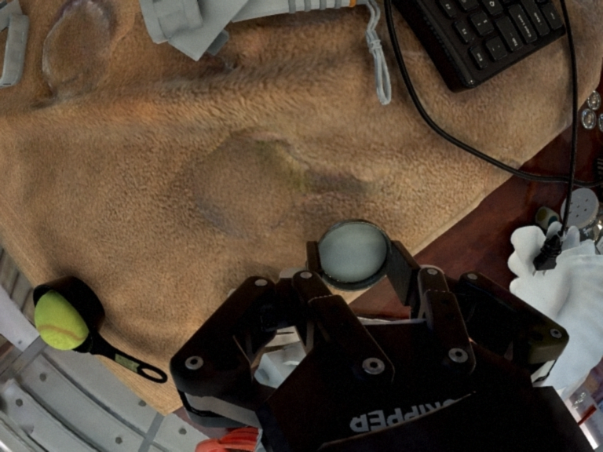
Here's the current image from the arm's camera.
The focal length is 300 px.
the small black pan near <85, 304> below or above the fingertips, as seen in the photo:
below
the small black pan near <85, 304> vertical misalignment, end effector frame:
down: 7.8 cm
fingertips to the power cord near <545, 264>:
18.6 cm
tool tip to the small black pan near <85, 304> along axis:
3.9 cm
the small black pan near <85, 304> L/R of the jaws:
left
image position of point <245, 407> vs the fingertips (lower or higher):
lower
